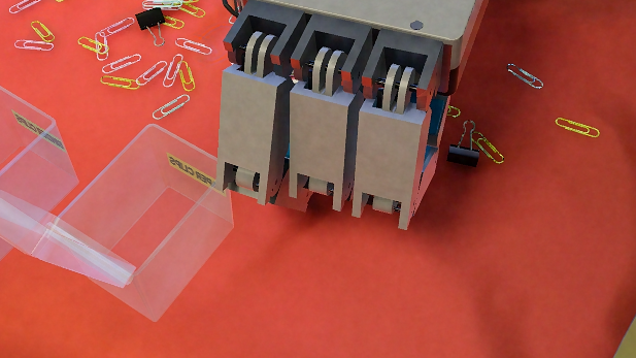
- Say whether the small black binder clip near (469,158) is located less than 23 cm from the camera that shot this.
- No.
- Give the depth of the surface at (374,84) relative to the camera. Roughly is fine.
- 30 cm.
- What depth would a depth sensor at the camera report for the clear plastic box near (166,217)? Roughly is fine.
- 42 cm.
